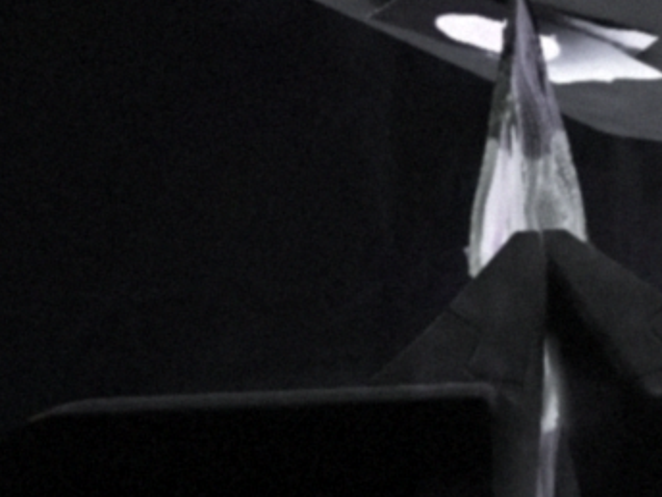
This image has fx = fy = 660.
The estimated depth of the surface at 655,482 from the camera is 51 mm.
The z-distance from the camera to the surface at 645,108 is 535 mm.
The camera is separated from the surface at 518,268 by 85 mm.
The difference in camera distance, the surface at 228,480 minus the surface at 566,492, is -154 mm.
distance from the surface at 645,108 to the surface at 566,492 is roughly 447 mm
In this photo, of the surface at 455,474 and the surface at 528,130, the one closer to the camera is the surface at 455,474.
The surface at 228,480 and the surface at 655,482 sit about 35 mm from each other.
